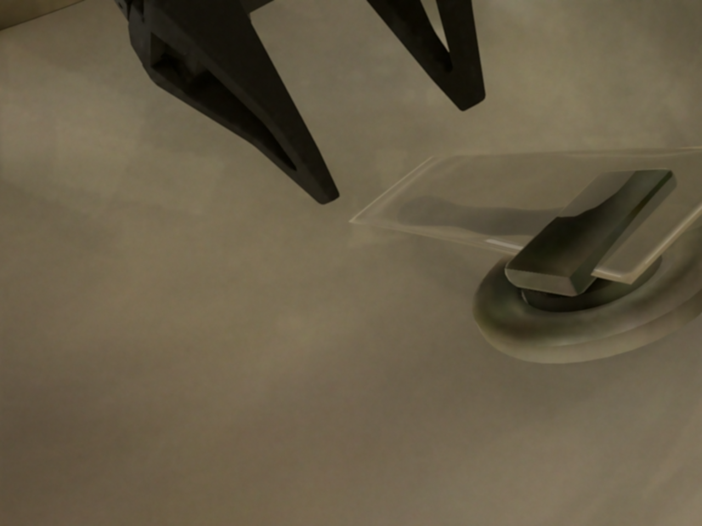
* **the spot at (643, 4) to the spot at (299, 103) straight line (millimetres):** 177
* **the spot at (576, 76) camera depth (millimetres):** 233
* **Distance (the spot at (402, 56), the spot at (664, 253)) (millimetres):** 203
